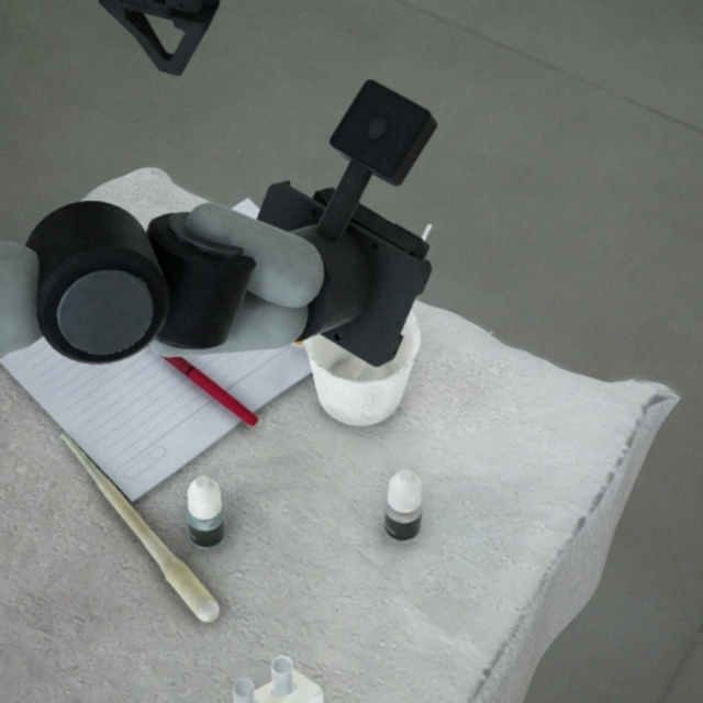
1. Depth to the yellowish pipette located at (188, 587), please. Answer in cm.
114.0
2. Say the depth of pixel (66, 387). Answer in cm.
123.1
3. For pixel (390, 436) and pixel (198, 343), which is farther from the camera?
pixel (390, 436)
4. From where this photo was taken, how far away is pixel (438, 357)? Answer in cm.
125.4
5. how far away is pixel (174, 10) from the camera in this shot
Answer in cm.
111.9
